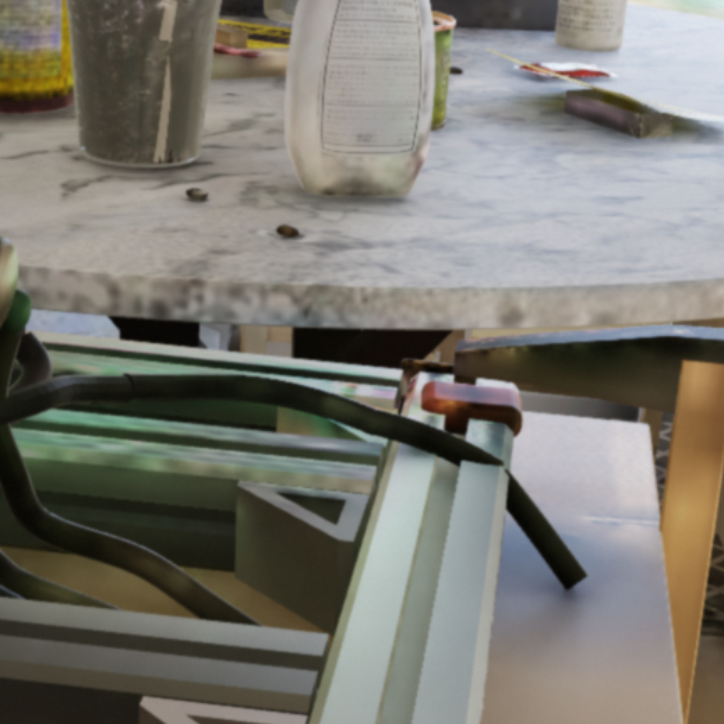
The front-to-back separation from the spot at (328, 539) back to the white plastic bottle near (363, 34) is thirty-seven centimetres.
The vector from the white plastic bottle near (363, 34) to the block near (604, 108) has a length of twenty-eight centimetres.
Seen from the camera, the block near (604, 108) lies at a depth of one hundred eleven centimetres.
Seen from the camera, the spot at (138, 324) lies at a depth of one hundred fifteen centimetres.
The spot at (235, 568) is at a depth of fifty-five centimetres.
